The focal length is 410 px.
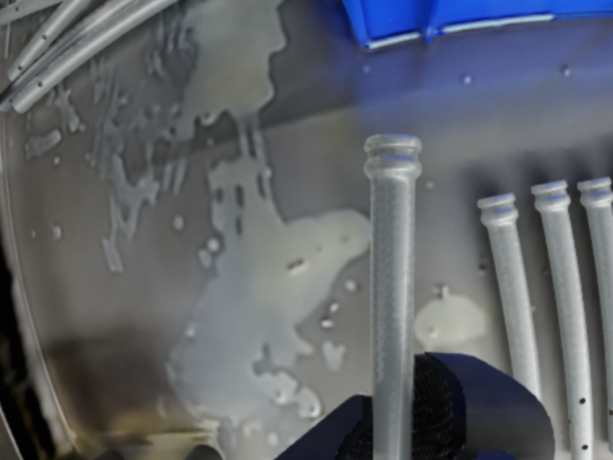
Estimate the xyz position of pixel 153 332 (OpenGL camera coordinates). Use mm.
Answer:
(-72, -45, -179)

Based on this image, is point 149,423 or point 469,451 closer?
point 469,451

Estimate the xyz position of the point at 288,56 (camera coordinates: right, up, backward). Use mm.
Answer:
(-10, 75, -169)

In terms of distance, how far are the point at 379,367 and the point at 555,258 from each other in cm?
8.8

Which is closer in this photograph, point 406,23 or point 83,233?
point 406,23

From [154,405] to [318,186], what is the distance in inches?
5.06

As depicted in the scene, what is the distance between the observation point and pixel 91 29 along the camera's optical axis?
0.179 metres

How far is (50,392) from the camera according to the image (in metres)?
0.193

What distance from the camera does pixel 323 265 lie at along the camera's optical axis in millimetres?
164

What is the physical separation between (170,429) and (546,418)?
0.569 feet

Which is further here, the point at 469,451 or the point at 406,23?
the point at 406,23

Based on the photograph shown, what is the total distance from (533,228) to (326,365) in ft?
0.336

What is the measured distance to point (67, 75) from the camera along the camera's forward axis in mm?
192

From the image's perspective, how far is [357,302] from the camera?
162 millimetres

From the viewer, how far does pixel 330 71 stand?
16.5 centimetres

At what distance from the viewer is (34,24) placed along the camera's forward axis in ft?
0.656

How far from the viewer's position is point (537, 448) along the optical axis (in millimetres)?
58

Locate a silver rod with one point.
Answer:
(521,352)
